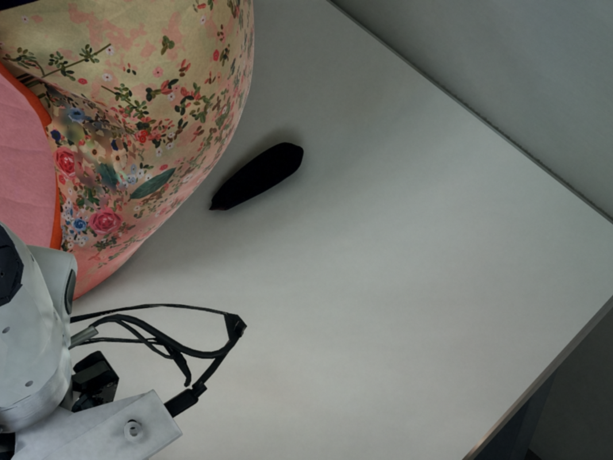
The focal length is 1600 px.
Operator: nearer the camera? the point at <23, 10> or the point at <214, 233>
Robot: The point at <23, 10>, it seems.
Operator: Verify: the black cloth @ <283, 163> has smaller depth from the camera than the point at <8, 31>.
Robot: Nope.
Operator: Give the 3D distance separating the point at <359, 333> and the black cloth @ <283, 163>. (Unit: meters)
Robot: Approximately 0.2 meters.
